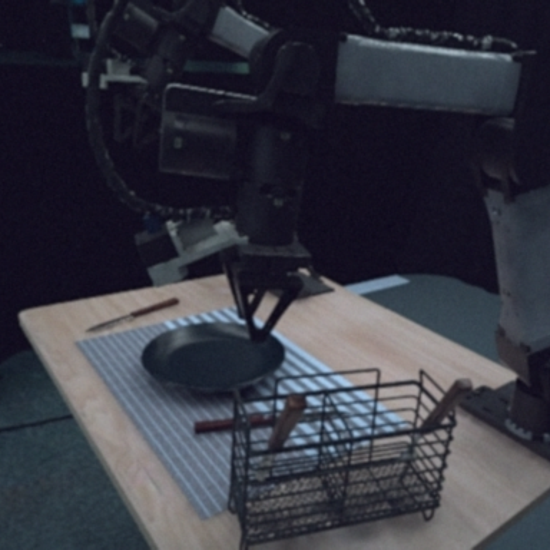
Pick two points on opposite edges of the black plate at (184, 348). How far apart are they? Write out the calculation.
Actual size ≈ 20.8 cm
Edges: (140, 357), (284, 357)
Apparent size = 284 − 140 = 144 px
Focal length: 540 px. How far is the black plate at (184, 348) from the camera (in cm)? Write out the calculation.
Depth = focal length × actual size / apparent size = 540 × 20.8 / 144 = 78.0 cm
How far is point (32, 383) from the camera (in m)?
1.916
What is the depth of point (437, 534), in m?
0.542
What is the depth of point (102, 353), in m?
0.828
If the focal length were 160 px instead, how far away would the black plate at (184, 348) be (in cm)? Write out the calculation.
Depth = focal length × actual size / apparent size = 160 × 20.8 / 144 = 23.1 cm
